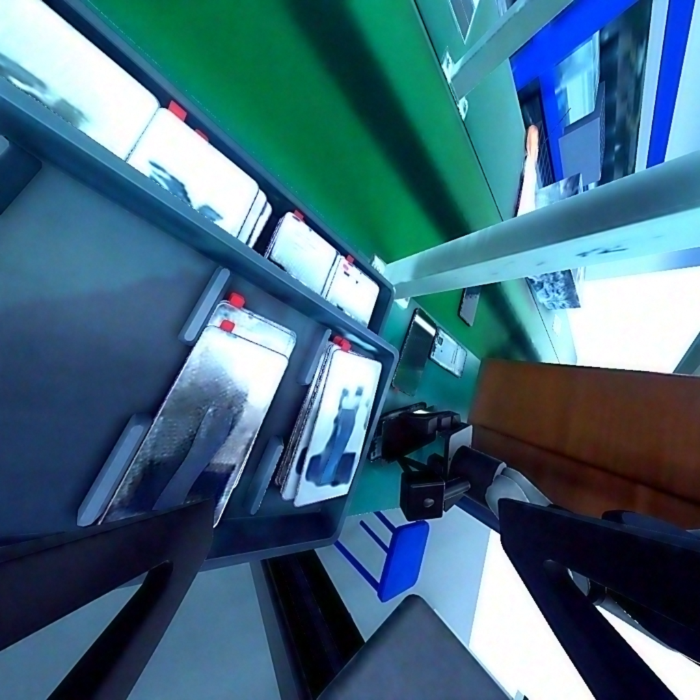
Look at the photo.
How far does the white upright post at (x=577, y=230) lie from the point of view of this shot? 16.1 cm
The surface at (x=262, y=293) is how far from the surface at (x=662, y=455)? 67.7 cm
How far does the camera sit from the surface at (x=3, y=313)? 11.3 cm
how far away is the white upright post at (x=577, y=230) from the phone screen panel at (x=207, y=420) 33.3 cm
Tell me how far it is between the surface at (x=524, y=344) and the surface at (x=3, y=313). 123.6 cm
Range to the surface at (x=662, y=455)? 34.6 cm
